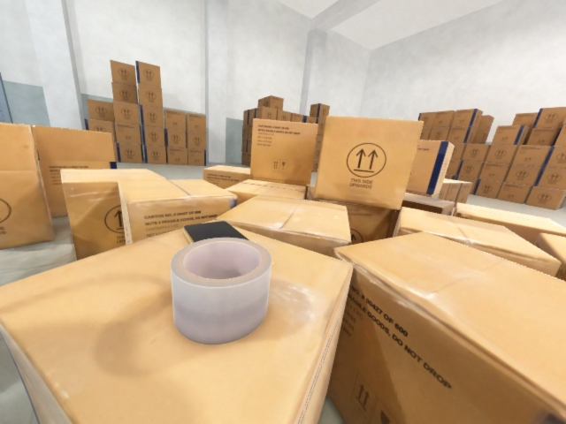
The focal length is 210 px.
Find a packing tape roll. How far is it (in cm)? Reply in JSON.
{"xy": [218, 300], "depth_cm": 17.7}
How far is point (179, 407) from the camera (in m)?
0.144
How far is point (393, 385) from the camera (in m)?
0.312
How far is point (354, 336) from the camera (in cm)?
37.8
